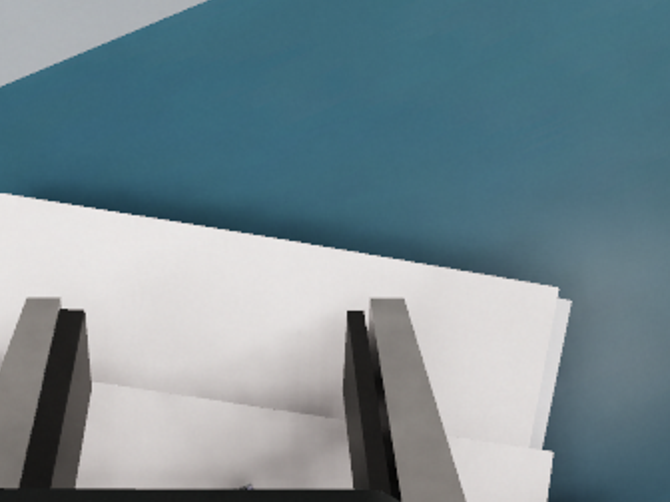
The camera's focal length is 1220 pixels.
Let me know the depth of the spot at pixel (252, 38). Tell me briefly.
6.9 in, roughly.
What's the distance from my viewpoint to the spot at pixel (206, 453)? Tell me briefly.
Maybe 6.1 in.
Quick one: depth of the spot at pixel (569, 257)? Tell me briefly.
The depth is 6.9 in.
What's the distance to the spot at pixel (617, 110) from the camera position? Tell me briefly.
Close to 7.0 in.
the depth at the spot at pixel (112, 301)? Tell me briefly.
Somewhere near 6.3 in.
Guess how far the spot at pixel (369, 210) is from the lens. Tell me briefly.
Roughly 6.8 in.
